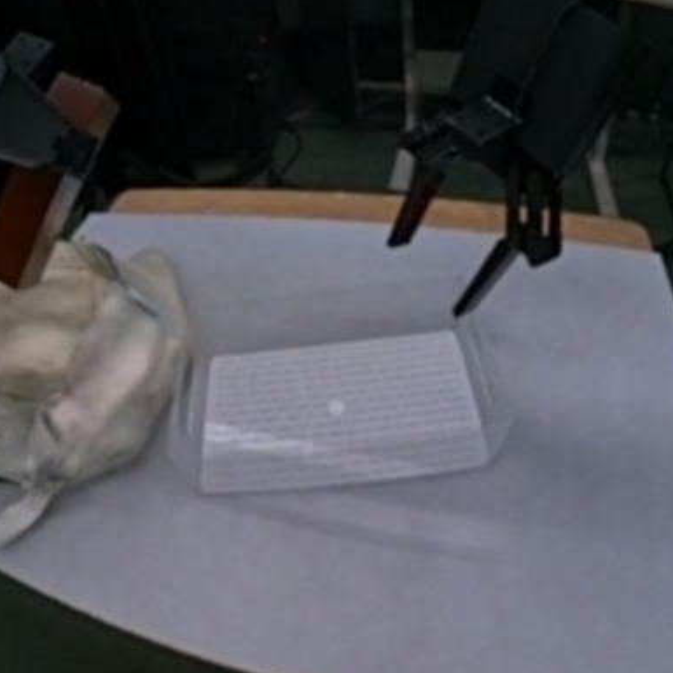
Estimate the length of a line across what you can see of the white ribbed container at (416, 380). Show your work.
Real size ≈ 16.9 cm
Edges: (322, 288), (345, 485)
Size in pixels = √((345 - 322)² + (485 - 288)²) = 198 px
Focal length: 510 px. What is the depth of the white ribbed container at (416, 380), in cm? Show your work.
Distance = focal length × real size / size in pixels = 510 × 16.9 / 198 = 43.5 cm
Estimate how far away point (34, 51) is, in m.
0.26
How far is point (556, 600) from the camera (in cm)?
29.9
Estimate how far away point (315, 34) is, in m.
1.85
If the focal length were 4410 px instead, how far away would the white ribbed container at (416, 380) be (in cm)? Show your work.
Distance = focal length × real size / size in pixels = 4410 × 16.9 / 198 = 376.4 cm
